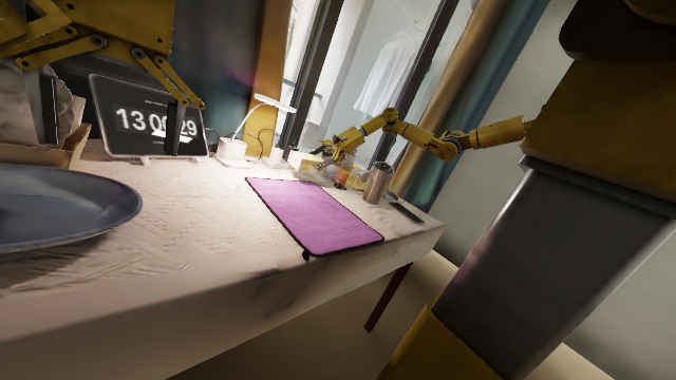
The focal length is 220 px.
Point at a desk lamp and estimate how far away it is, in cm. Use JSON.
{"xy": [229, 149], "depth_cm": 74.8}
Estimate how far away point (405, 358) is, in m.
0.419
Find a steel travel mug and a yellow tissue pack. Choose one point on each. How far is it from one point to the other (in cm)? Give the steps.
Steel travel mug: pixel (374, 179), depth ≈ 87.9 cm
Yellow tissue pack: pixel (301, 157), depth ≈ 80.4 cm
Difference in the image plane ≈ 28.8 cm
Depth difference = 87.9 - 80.4 = 7.5 cm
Distance = sqrt(difference in the image plane^2 + depth difference^2) = sqrt(28.8^2 + 7.5^2) = 29.8 cm
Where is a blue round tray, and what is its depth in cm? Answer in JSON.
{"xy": [27, 213], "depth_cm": 30.7}
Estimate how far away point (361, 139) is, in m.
0.869
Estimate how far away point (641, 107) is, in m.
0.199
